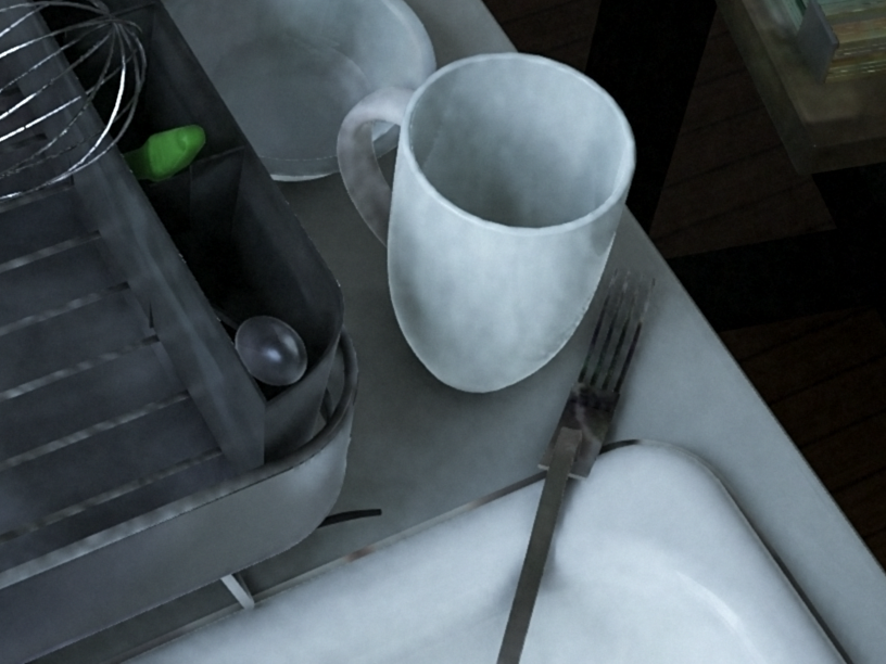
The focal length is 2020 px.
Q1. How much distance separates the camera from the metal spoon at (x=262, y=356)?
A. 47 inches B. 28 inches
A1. B

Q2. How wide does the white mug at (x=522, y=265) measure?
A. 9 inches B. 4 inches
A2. B

